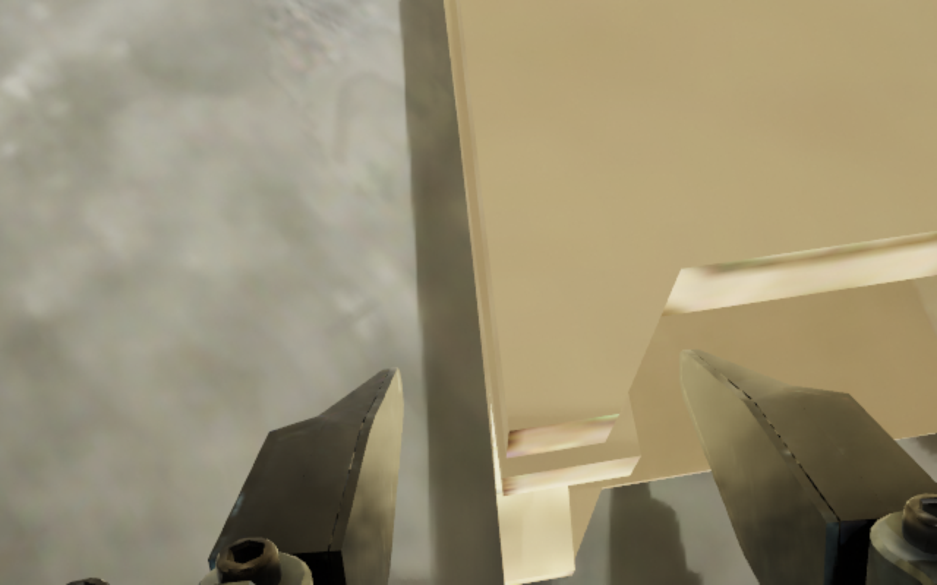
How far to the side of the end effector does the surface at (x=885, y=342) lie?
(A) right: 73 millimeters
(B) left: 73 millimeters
A
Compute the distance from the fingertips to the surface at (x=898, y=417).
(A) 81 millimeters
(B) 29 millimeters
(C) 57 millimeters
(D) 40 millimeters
A
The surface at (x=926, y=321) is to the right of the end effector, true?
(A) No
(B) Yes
B
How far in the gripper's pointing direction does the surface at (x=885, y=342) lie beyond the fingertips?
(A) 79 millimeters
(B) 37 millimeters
B
